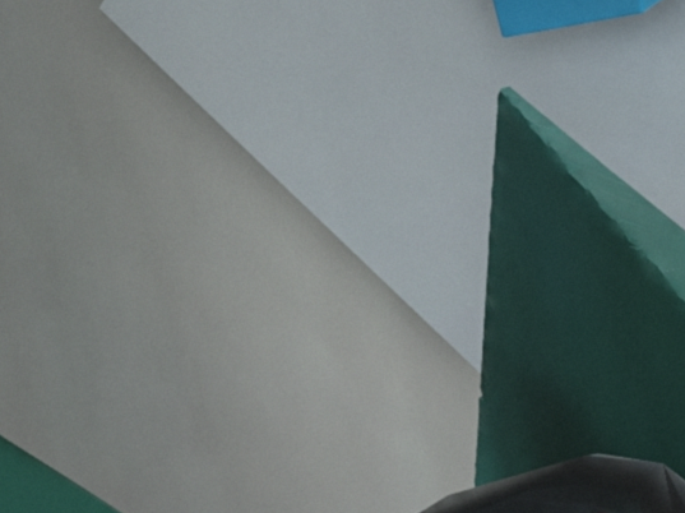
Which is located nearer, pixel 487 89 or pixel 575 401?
pixel 575 401

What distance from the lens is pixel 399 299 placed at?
0.246 m

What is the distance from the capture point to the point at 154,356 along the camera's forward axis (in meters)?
0.284

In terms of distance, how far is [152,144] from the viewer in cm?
26.2

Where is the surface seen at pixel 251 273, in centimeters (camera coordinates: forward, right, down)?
(26.2, -1.7, 0.3)

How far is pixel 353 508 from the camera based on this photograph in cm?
27.1

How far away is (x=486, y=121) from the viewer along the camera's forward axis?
0.212 metres

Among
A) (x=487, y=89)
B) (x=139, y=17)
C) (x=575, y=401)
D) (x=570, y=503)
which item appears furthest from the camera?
(x=139, y=17)

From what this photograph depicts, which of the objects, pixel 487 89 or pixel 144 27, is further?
pixel 144 27

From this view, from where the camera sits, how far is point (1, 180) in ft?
0.944

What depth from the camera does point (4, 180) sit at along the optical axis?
287mm

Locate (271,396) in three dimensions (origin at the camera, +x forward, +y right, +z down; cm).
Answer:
(27.1, -1.4, 2.7)

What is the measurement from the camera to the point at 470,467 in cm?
25.2

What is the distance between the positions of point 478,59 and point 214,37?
0.049 metres

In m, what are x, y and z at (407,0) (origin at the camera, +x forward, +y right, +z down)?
(0.211, 0.010, -0.039)

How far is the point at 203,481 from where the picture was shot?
291 mm

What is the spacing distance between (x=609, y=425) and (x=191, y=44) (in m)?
0.154

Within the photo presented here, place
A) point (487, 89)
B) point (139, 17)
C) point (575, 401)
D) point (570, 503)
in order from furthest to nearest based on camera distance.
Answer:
point (139, 17), point (487, 89), point (575, 401), point (570, 503)

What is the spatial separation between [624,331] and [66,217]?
204 mm

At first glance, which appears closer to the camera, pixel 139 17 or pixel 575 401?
pixel 575 401

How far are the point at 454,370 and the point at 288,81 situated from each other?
0.058 meters

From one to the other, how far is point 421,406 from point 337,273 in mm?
28
